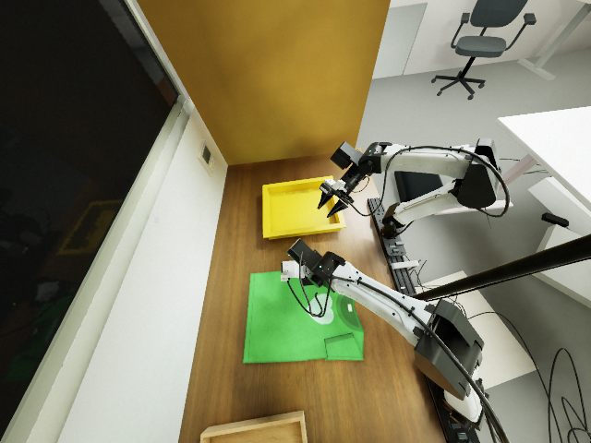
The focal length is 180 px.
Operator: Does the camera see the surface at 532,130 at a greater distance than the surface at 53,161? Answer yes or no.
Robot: Yes
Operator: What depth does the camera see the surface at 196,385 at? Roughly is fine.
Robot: 59 cm.
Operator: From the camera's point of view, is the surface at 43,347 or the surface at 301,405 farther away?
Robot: My answer is the surface at 301,405.
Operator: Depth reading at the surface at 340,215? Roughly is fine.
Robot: 79 cm from the camera.
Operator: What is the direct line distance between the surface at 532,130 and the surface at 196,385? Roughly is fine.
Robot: I get 188 cm.
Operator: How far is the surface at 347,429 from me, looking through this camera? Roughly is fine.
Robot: Roughly 51 cm from the viewpoint.
